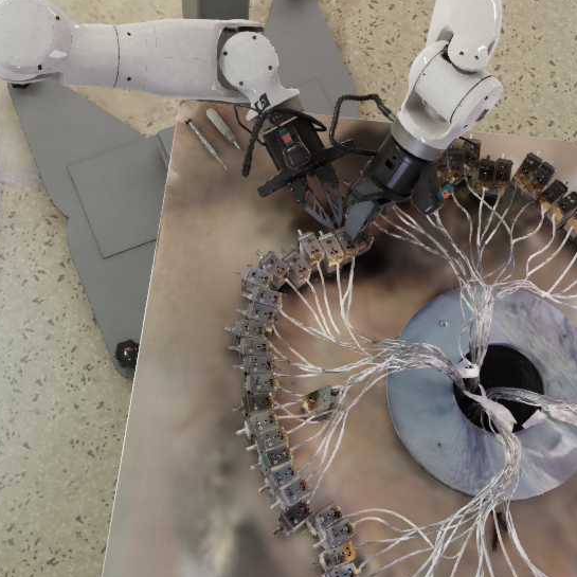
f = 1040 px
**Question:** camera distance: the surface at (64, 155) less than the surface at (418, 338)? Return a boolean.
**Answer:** false

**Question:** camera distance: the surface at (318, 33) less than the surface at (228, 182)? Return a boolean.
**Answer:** false

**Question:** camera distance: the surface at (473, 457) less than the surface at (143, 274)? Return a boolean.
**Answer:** true

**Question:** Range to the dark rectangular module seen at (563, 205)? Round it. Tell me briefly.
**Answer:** Somewhere near 5 feet.

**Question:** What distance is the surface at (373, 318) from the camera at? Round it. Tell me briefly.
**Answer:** It's about 5 feet away.

